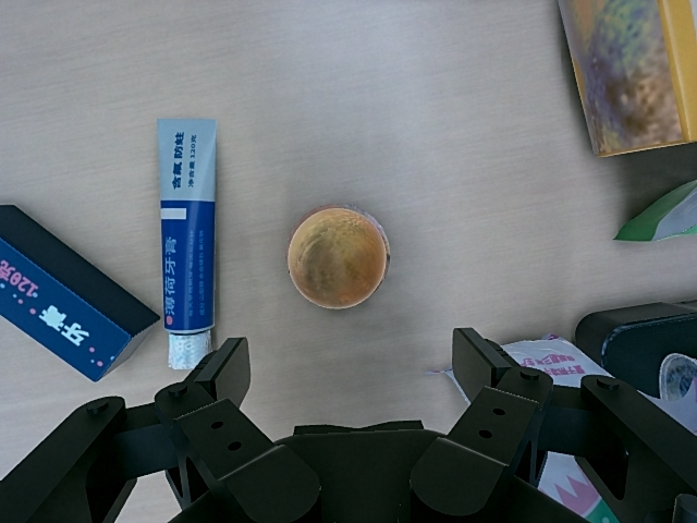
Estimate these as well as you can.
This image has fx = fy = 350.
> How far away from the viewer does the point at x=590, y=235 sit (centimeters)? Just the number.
27.4
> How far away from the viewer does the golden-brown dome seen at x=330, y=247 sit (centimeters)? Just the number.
22.0
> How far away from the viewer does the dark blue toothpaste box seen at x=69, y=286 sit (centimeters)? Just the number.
24.5
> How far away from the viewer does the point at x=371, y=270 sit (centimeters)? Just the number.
23.0
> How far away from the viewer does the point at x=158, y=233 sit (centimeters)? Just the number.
27.7
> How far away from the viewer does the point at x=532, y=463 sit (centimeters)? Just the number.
8.0
